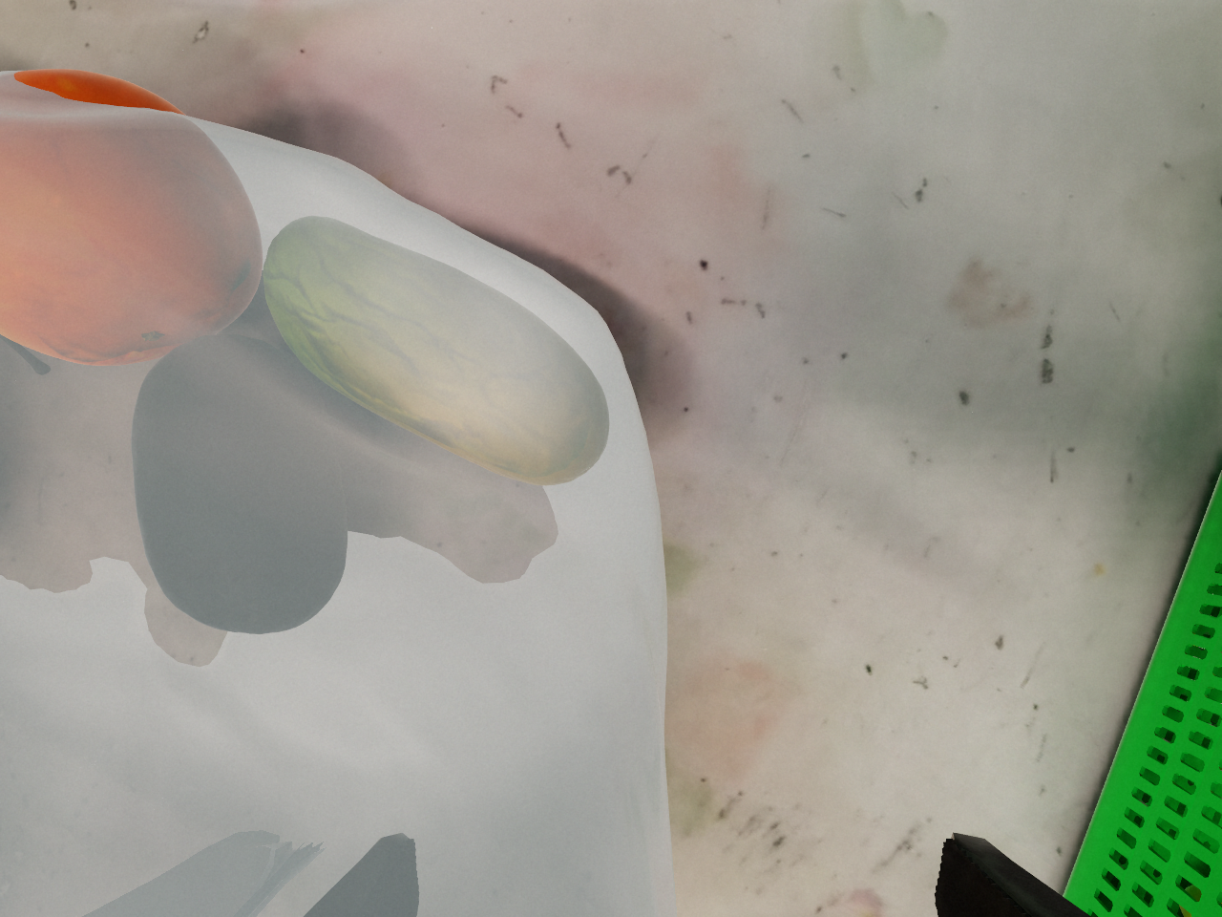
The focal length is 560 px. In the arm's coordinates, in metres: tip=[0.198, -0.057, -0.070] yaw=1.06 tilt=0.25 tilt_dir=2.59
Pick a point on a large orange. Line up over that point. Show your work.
Large orange: at (44, 79)
Spot straight below the gripper: (661, 775)
Error right in the picture ≈ -0.149 m
Error up in the picture ≈ 0.151 m
Picture right, in the arm's axes = (cos(yaw), sin(yaw)) = (cos(1.06), sin(1.06)) = (0.489, 0.872)
Picture up, in the arm's axes = (-sin(yaw), cos(yaw)) = (-0.872, 0.489)
Move = error right · picture right + error up · picture up = -0.149 · (0.489, 0.872) + 0.151 · (-0.872, 0.489) = (-0.205, -0.056) m
New position = tip + move = (0.198, -0.057) + (-0.205, -0.056) = (-0.007, -0.113) m
Distance to move = √((-0.205)² + (-0.056)²) = 0.213 m
Lined up to begin with (within 0.02 m)? 0.213 ≥ 0.02, so no
